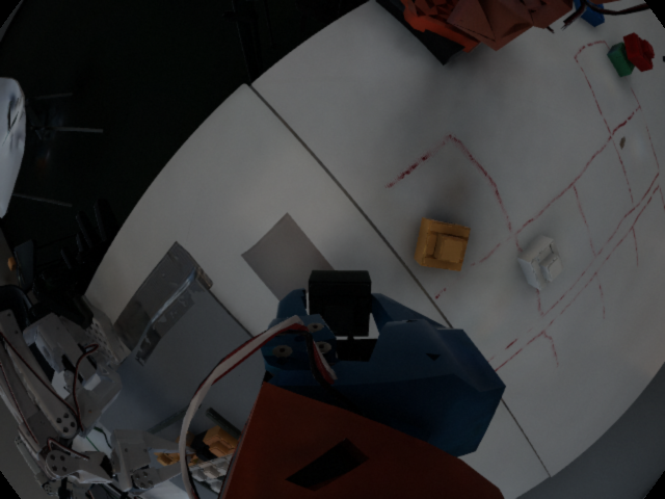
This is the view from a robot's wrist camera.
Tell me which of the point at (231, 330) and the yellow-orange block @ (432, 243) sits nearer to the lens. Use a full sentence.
Depth-wise, of the point at (231, 330) and the yellow-orange block @ (432, 243), the nearer is the yellow-orange block @ (432, 243).
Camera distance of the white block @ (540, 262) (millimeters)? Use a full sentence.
The distance from the camera to the white block @ (540, 262) is 179 mm.
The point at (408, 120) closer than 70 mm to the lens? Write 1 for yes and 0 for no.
0
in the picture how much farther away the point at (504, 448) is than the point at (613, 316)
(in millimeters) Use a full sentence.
The depth gap between the point at (613, 316) and the farther point at (504, 448) is 50 mm.
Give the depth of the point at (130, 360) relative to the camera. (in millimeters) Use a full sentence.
The distance from the camera to the point at (130, 360) is 237 mm.
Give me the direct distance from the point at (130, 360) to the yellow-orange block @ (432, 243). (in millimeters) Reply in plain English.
Straight-line distance, the point at (130, 360) to the yellow-orange block @ (432, 243): 331 mm.
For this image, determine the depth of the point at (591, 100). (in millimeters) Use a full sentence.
Looking through the camera, the point at (591, 100) is about 160 mm away.
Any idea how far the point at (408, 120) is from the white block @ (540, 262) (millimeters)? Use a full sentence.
A string stretched from the point at (408, 120) to the white block @ (540, 262) would measure 155 mm.
